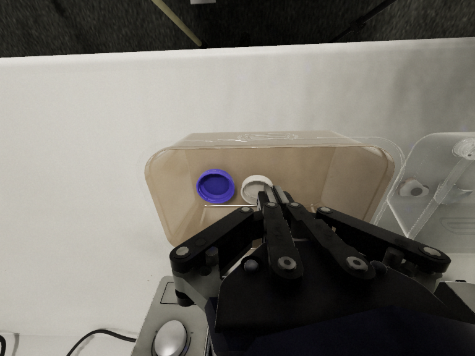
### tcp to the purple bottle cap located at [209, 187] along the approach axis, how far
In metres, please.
0.024

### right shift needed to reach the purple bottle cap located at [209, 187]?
no

